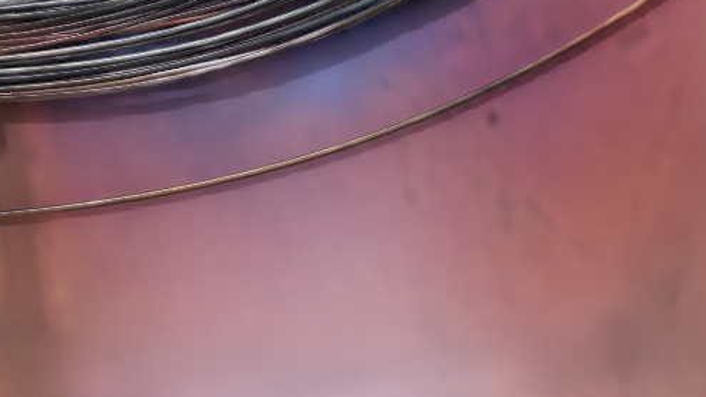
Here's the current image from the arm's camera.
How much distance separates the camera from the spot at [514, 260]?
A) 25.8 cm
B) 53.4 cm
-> A
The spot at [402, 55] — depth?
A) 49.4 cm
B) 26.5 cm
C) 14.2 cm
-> B
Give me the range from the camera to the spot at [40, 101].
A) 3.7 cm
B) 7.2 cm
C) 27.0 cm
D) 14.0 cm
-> C
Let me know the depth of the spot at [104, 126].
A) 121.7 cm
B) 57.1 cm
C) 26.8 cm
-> C
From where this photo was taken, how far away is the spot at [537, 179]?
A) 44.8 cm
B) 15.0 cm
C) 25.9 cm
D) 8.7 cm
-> C
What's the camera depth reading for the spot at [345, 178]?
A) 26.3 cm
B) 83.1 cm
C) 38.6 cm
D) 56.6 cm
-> A
